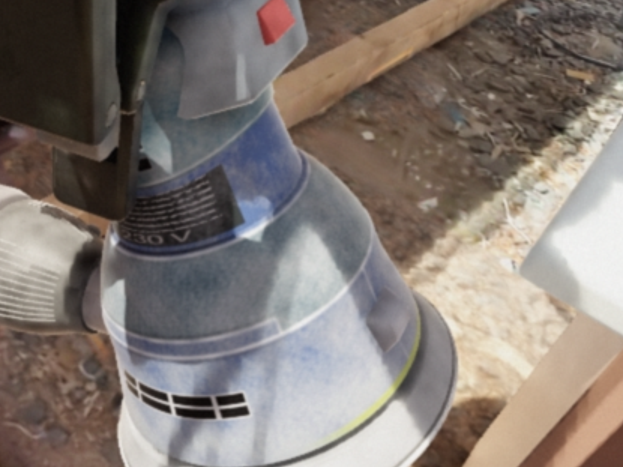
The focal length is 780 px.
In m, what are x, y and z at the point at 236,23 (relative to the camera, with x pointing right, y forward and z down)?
(-0.017, 0.179, -0.049)

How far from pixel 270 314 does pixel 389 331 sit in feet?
0.131

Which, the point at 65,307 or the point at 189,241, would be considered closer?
the point at 189,241

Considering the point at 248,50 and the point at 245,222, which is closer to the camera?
the point at 248,50

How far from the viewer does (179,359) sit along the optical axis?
220 millimetres

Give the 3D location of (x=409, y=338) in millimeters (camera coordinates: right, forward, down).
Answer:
(30, 252, 33)

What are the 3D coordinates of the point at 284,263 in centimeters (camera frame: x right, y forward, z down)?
(-0.8, 21.7, 0.8)

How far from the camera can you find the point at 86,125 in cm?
14.7

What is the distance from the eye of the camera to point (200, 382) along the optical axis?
0.731 feet

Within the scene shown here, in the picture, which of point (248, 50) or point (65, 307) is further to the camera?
point (65, 307)

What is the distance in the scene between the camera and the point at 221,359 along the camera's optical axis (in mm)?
218

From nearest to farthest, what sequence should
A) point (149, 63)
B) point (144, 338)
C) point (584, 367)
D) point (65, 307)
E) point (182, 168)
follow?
point (149, 63) → point (182, 168) → point (144, 338) → point (65, 307) → point (584, 367)

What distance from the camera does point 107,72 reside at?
0.476ft

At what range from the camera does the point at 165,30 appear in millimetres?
181

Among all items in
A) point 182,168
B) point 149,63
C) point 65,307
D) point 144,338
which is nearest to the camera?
point 149,63

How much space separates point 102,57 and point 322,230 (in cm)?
10.0

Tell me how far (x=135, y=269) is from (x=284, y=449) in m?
0.068

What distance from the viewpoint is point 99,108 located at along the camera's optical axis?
14.8 cm

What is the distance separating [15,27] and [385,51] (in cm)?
84.1

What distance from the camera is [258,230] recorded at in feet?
0.709

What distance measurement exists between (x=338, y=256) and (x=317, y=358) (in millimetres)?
30

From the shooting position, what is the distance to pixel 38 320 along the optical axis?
29.1 cm

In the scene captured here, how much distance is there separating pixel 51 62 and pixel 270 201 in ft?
0.301
